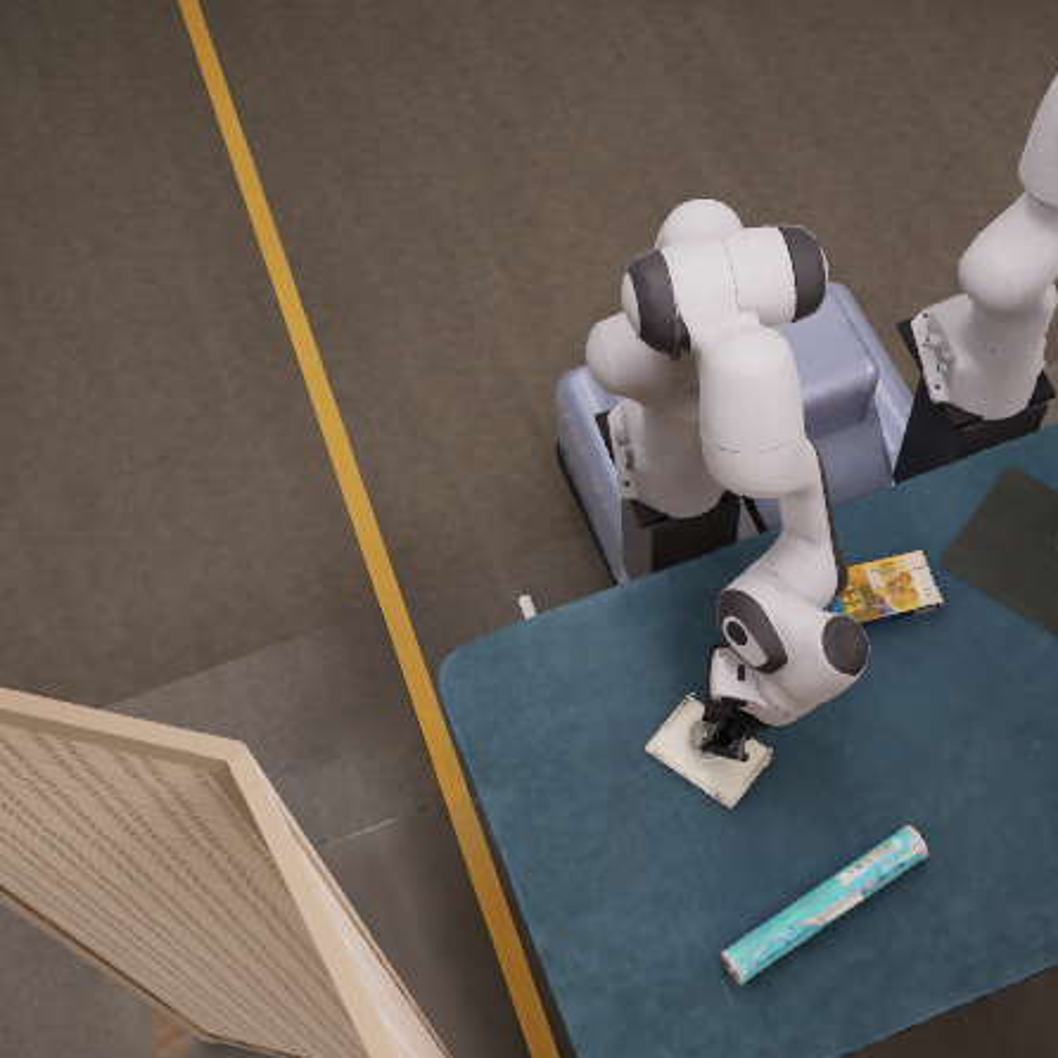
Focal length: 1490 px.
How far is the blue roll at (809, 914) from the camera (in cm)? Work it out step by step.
True size ≈ 30.1 cm
Edges: (728, 971), (920, 837)
Size in the image = sqrt((920 - 728)^2 + (971 - 837)^2) = 234 px
Distance = focal length * true size / size in the image = 1490 * 30.1 / 234 = 191.7 cm
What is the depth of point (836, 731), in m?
2.027
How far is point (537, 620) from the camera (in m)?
2.114
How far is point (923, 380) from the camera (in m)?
2.336
